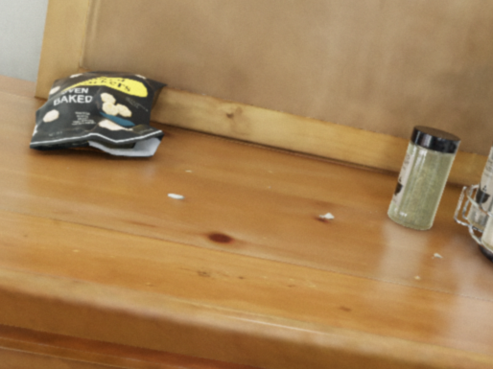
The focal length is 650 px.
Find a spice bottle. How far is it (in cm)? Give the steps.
Position in the image: (423, 194)
Edges: (408, 226), (432, 149)
Span in the image = sqrt((432 - 408)^2 + (226 - 149)^2) = 81 px
Real span ≈ 7.6 cm
Distance = focal length * real span / span in the image = 650 * 7.6 / 81 = 61.0 cm
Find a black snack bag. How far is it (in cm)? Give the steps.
Position in the image: (71, 124)
Edges: (38, 108), (150, 115)
Span in the image = sqrt((150 - 38)^2 + (115 - 108)^2) = 112 px
Real span ≈ 10.9 cm
Distance = focal length * real span / span in the image = 650 * 10.9 / 112 = 63.3 cm
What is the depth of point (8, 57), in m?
0.830
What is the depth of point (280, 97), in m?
0.752
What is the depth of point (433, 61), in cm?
75.3
